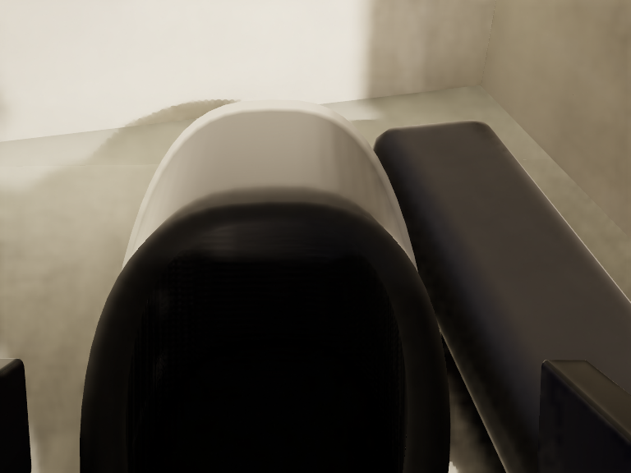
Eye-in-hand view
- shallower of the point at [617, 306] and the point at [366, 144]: The point at [617, 306]
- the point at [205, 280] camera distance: 153 millimetres
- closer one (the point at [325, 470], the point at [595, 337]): The point at [325, 470]
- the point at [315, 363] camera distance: 170 millimetres
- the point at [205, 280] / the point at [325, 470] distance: 50 millimetres
